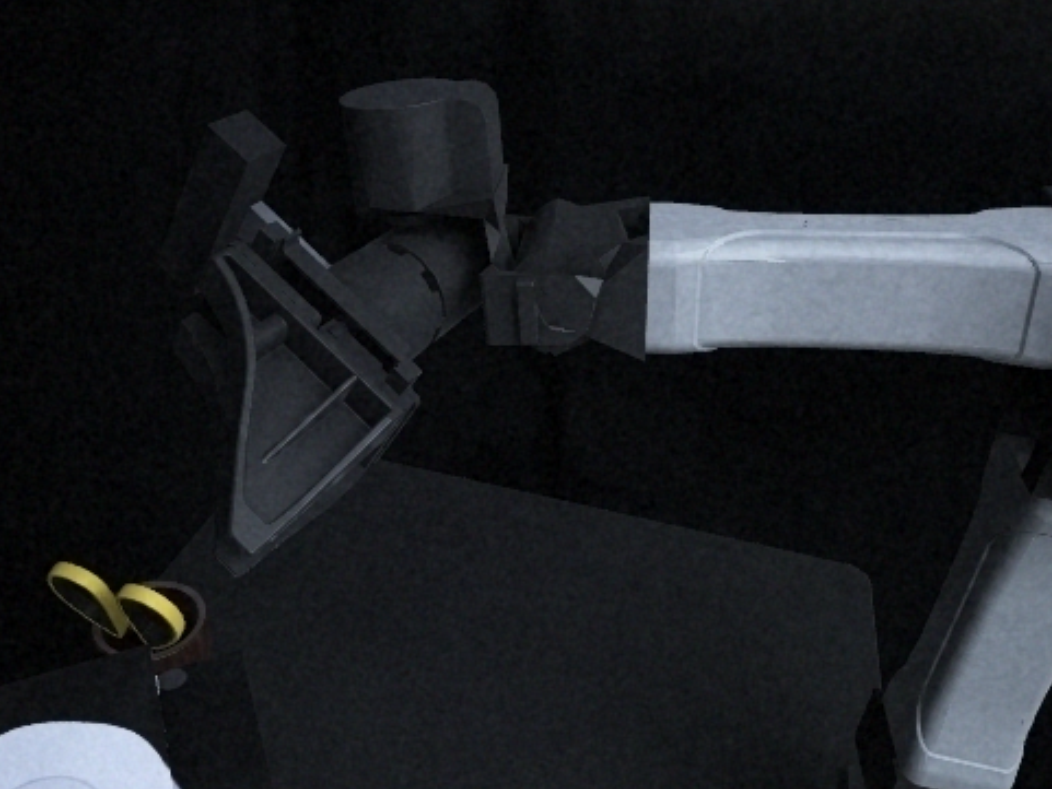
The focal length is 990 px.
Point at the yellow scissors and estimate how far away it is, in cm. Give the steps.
Location: (121, 617)
Edges: (50, 571), (180, 635)
Span in the image = sqrt((180 - 50)^2 + (635 - 571)^2) = 145 px
True span: about 9.0 cm
Distance = focal length * true span / span in the image = 990 * 9.0 / 145 = 61.4 cm
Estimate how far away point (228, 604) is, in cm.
84.4
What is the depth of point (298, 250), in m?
0.413
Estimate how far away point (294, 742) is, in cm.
72.2
